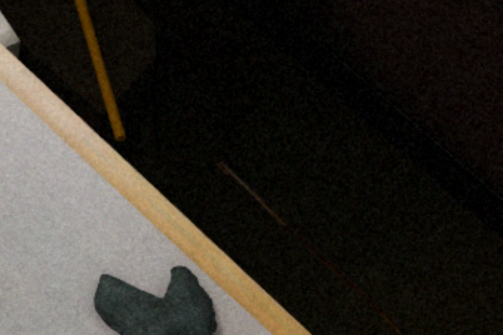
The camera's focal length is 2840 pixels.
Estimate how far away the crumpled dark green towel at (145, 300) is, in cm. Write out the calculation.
Actual size ~ 18.8 cm
Edges: (93, 300), (211, 300)
Size in pixels = 211 - 93 = 118 px
Depth = focal length * actual size / size in pixels = 2840 * 18.8 / 118 = 452.5 cm
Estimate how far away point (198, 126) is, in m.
5.756
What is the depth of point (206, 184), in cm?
565.7
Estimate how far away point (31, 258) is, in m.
4.564
